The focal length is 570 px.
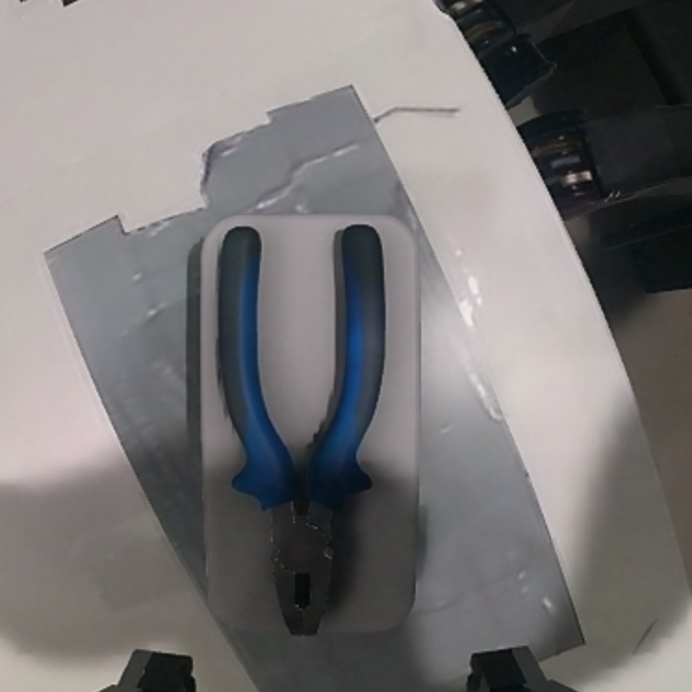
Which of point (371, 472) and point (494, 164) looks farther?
point (494, 164)

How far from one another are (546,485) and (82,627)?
0.251 m

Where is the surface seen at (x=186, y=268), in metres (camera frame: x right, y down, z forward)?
(-0.074, -0.035, 0.252)

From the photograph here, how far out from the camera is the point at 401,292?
0.659 ft

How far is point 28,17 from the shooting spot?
0.242m

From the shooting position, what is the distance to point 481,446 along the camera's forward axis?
26.3 cm

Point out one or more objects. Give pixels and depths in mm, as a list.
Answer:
- blue pliers (362, 379): 185 mm

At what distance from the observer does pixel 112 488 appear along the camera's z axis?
254 millimetres

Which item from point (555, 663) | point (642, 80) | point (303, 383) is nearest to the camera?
point (303, 383)

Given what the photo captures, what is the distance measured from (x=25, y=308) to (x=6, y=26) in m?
0.165

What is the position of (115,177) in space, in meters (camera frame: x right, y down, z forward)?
(-0.112, -0.080, 0.249)

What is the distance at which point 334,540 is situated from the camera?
0.664 ft

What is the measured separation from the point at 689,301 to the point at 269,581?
114.2 centimetres

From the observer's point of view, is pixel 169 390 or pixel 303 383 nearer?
pixel 303 383

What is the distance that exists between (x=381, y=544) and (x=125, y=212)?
0.187 meters

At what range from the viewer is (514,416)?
26.3 centimetres

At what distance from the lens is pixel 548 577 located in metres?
0.267

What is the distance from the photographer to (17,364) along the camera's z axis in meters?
0.249
